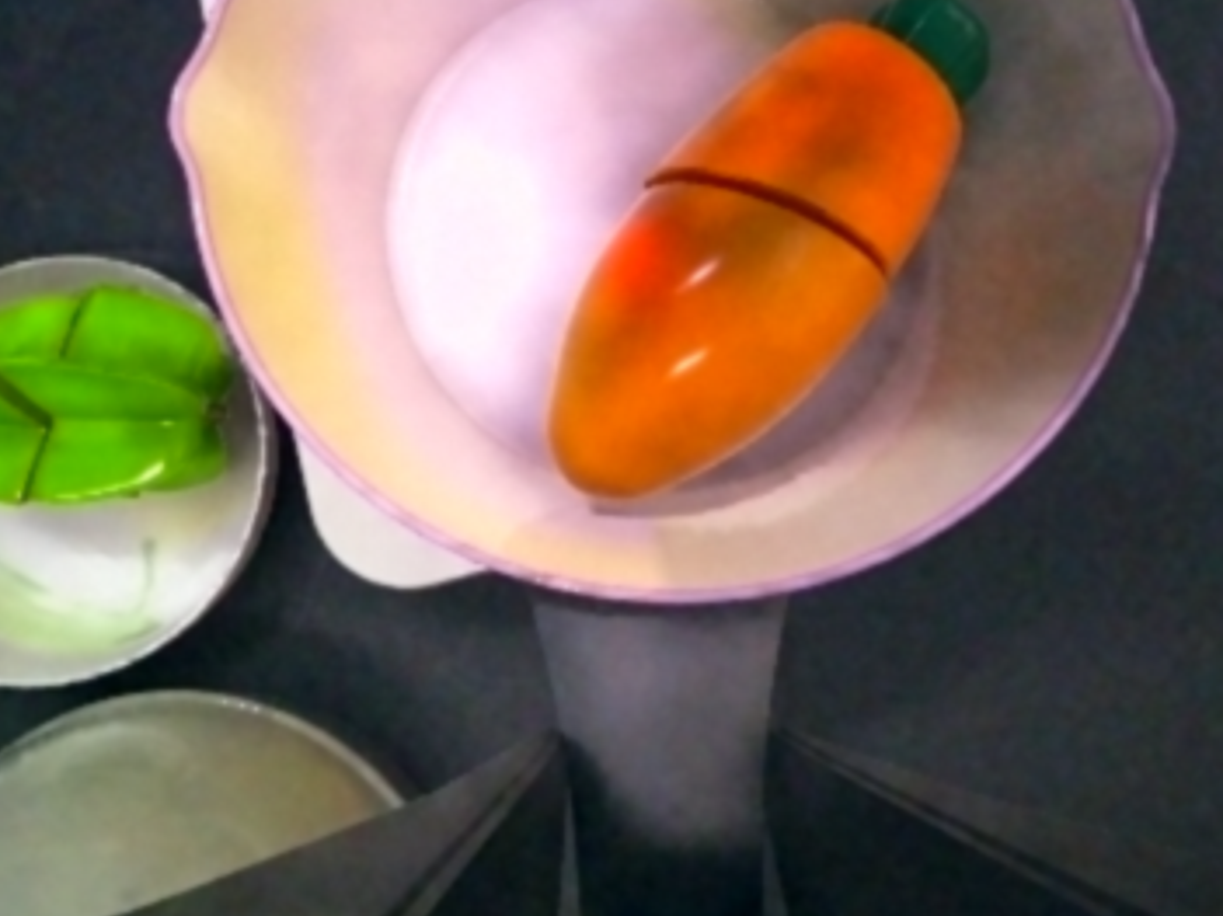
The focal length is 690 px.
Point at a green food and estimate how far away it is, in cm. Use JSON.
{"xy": [127, 402], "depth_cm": 13.9}
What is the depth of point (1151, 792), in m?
0.166
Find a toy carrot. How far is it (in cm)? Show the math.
Pixel: (750, 304)
Opposite edges: (580, 490), (790, 210)
Apparent size = sqrt((790 - 580)^2 + (490 - 210)^2) = 350 px
Real size ≈ 4.3 cm
Depth = focal length * real size / apparent size = 690 * 4.3 / 350 = 8.5 cm
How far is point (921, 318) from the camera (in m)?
0.109
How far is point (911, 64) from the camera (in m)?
0.087
